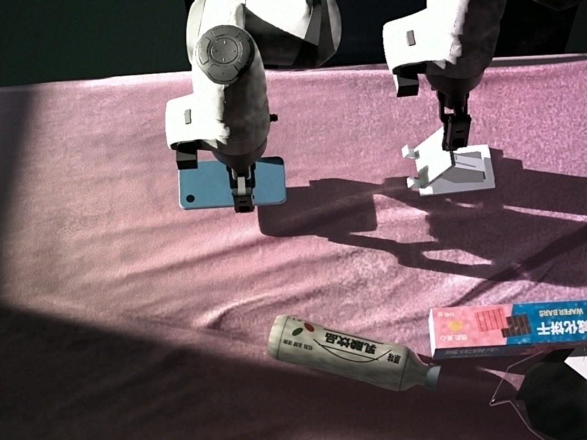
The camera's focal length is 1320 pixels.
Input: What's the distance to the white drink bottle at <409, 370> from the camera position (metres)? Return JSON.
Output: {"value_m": 1.70}
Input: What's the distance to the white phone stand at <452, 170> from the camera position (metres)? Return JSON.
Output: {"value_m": 1.86}
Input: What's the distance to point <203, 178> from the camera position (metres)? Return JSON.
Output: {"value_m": 1.82}
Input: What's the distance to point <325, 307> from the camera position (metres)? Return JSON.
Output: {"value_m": 1.79}
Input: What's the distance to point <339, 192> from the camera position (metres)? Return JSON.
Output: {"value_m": 1.86}
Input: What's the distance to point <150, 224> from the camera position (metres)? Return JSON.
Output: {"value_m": 1.85}
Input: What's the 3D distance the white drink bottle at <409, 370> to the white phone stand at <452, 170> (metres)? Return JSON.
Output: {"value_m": 0.32}
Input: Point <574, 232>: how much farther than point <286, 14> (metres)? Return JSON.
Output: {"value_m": 0.26}
